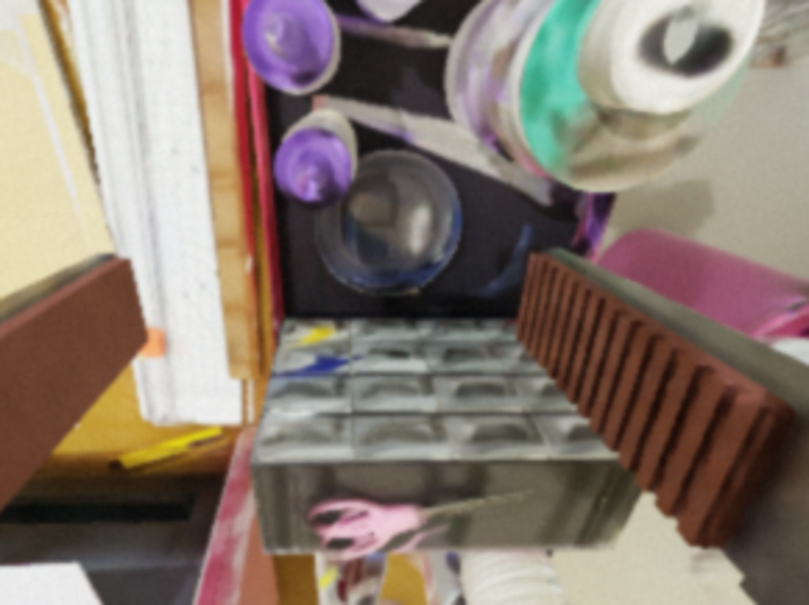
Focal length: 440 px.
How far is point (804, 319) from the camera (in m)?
0.71
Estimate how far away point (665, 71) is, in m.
0.13
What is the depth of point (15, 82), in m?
0.26
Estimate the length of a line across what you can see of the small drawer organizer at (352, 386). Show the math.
Real span ~ 16.9 cm
Opposite edges: (446, 312), (446, 552)
Span in the image = 552 - 312 = 240 px
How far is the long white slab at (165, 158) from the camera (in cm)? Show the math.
Real span ~ 7.4 cm
Opposite edges: (97, 167), (208, 154)
Span in the image = sqrt((208 - 97)**2 + (167 - 154)**2) = 112 px
Depth = focal length * real span / span in the image = 440 * 7.4 / 112 = 29.1 cm
